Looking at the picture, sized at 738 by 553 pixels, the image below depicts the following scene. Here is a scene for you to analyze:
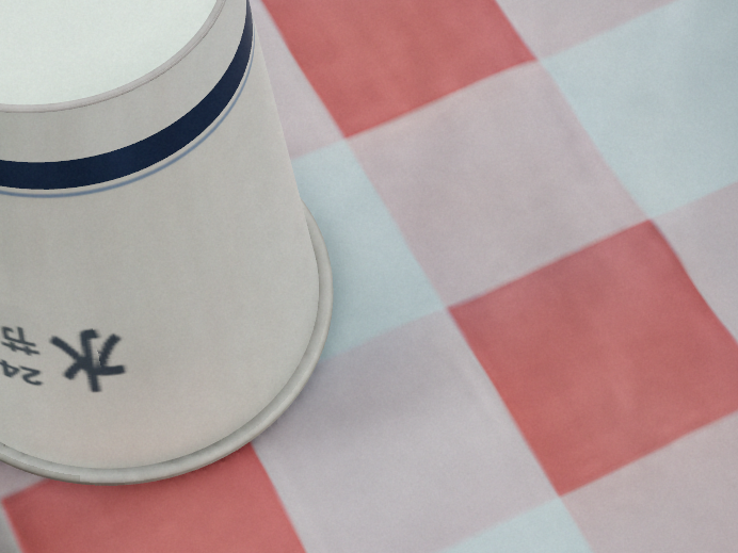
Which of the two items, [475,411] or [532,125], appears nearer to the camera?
[475,411]

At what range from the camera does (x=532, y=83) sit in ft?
1.293

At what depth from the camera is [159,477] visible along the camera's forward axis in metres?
0.350

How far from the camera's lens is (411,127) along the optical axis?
0.390 meters

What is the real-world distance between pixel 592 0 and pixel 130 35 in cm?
13.2

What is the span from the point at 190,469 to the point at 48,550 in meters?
0.026

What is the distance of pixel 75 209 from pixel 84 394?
4.4 cm

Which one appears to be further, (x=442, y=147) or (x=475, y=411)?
(x=442, y=147)

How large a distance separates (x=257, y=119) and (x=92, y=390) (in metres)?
0.051

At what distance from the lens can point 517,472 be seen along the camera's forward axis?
1.147 feet

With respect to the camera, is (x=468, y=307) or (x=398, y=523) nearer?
(x=398, y=523)

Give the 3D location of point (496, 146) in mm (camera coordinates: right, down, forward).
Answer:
(23, -23, 387)

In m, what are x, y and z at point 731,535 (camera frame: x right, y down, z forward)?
(0.057, 0.041, 0.343)

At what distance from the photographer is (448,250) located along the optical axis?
0.374m

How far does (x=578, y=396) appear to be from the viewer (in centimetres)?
35.8

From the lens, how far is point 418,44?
40.0cm

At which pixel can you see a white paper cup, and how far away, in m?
(135, 132), 0.293 m

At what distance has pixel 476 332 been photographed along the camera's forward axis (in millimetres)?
365
